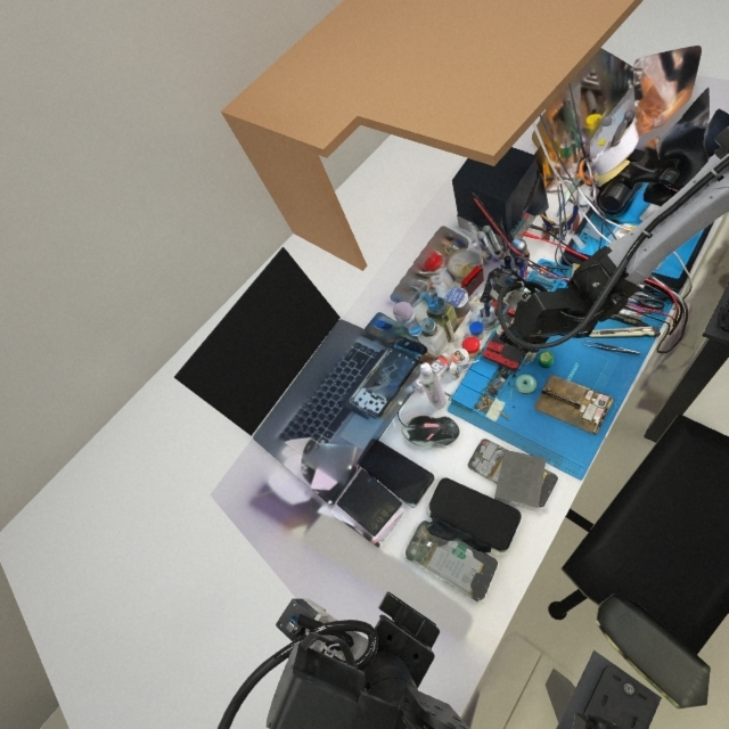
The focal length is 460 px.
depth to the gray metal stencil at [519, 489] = 85 cm
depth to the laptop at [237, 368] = 101 cm
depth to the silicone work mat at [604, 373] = 91 cm
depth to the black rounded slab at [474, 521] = 84 cm
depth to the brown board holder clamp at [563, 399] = 90 cm
